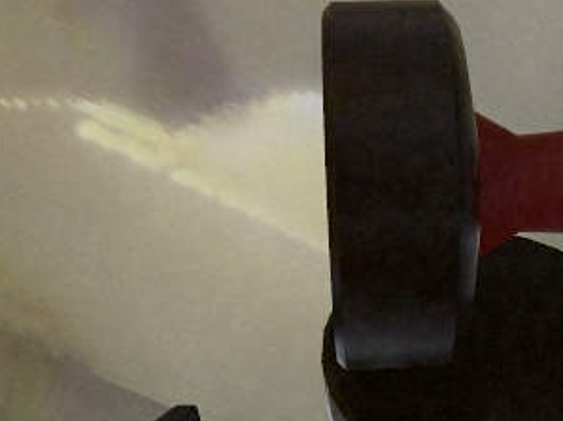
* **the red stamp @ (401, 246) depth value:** 85 mm.
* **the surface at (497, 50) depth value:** 117 mm.
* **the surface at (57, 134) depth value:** 141 mm.
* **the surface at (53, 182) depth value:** 146 mm.
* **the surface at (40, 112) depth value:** 139 mm.
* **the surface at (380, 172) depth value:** 84 mm.
